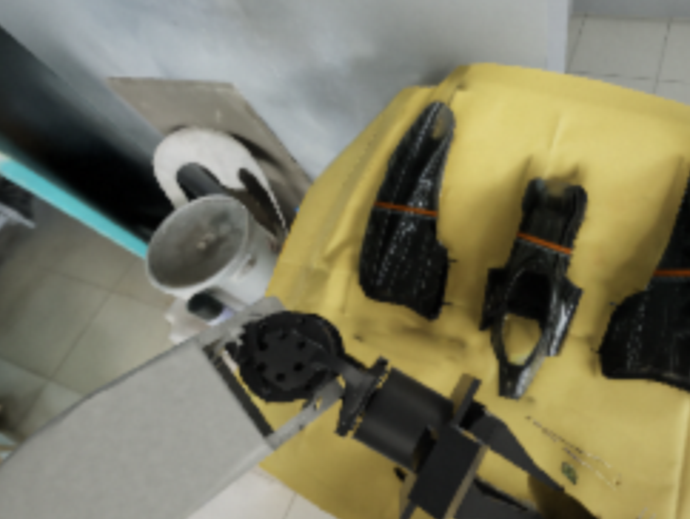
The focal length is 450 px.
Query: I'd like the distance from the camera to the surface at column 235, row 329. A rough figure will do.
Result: The photo places the surface at column 235, row 329 at a depth of 32 cm.
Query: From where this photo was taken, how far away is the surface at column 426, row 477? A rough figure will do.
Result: In this image, the depth of the surface at column 426, row 477 is roughly 23 cm.
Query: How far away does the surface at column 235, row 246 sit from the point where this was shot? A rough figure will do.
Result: The distance from the camera to the surface at column 235, row 246 is 117 cm.
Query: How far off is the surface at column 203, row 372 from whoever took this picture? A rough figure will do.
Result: The photo places the surface at column 203, row 372 at a depth of 31 cm.
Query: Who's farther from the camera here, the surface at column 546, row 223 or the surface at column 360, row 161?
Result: Comparing the surface at column 546, row 223 with the surface at column 360, row 161, the object at greater depth is the surface at column 360, row 161.
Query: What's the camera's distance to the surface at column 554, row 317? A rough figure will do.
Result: In camera coordinates, the surface at column 554, row 317 has a depth of 44 cm.
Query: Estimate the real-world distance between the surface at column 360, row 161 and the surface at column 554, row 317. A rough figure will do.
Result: The segment joining the surface at column 360, row 161 and the surface at column 554, row 317 has a length of 36 cm.
